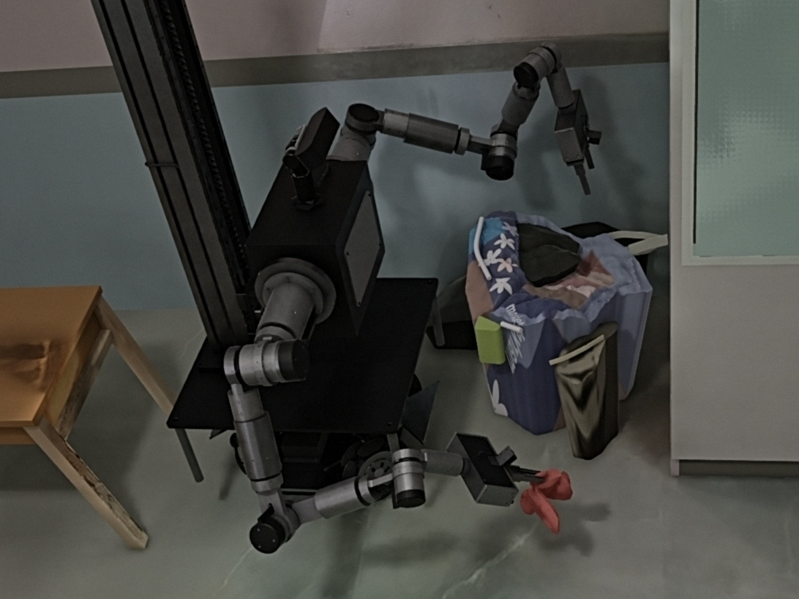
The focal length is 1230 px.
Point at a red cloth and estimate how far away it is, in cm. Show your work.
Pixel: (535, 492)
Opposite edges: (539, 516), (555, 468)
Size in the image = √((555 − 539)² + (516 − 468)²) = 51 px
Physical size ≈ 10.3 cm
Depth = focal length × physical size / size in the image = 1230 × 10.3 / 51 = 248.4 cm
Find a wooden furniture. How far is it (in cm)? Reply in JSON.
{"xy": [58, 354], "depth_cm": 258.7}
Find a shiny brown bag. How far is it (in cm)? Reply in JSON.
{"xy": [596, 388], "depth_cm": 269.5}
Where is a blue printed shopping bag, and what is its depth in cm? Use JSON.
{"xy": [506, 325], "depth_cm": 263.1}
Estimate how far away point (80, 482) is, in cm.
259.6
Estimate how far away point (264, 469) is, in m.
2.268
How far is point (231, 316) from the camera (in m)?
2.578
